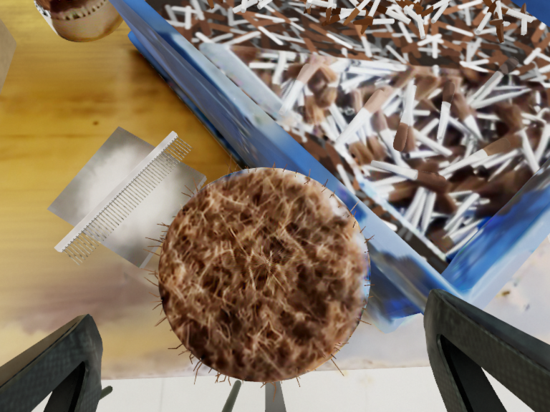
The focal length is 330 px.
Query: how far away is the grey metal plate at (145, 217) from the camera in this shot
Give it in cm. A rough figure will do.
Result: 31 cm
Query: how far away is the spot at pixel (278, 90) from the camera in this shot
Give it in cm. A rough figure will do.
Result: 24 cm
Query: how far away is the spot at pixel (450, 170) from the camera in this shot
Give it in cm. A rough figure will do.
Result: 25 cm
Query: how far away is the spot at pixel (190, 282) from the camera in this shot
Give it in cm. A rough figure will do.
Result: 13 cm
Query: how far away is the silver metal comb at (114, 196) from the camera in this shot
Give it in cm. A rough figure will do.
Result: 31 cm
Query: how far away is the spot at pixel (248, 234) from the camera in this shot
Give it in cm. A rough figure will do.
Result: 14 cm
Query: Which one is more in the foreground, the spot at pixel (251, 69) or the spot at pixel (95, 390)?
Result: the spot at pixel (95, 390)
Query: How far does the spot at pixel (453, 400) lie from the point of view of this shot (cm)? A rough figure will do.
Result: 8 cm
